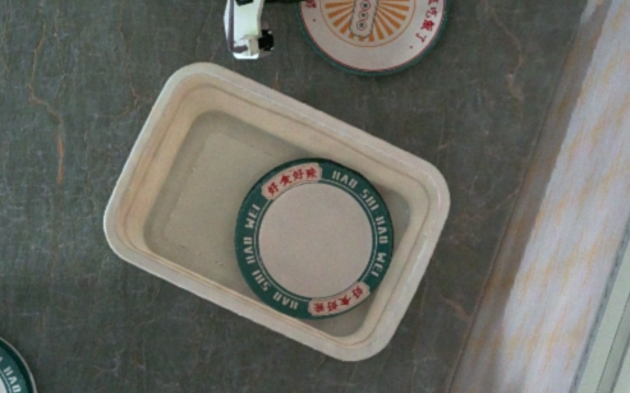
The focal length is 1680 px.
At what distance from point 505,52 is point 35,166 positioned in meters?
0.571

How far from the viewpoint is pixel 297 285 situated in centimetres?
192.9

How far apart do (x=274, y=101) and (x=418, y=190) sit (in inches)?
7.78

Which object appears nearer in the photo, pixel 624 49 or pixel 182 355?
pixel 624 49

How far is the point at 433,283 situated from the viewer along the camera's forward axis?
196.3 centimetres

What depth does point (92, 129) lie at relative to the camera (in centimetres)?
197.2

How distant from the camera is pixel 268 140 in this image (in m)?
1.969

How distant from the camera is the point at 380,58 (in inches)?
77.77

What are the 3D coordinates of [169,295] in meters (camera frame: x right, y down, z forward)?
(-0.170, 0.116, 1.955)

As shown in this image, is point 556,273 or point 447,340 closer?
point 556,273

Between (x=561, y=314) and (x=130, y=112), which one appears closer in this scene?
(x=561, y=314)

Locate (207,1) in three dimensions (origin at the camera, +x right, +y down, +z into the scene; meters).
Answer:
(-0.127, -0.231, 1.990)

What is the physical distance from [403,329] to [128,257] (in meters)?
0.363

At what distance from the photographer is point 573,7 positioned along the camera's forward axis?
6.558 feet

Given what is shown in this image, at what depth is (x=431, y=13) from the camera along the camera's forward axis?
1981 mm

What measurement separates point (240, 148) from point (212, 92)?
0.389 ft

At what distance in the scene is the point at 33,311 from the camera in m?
1.949
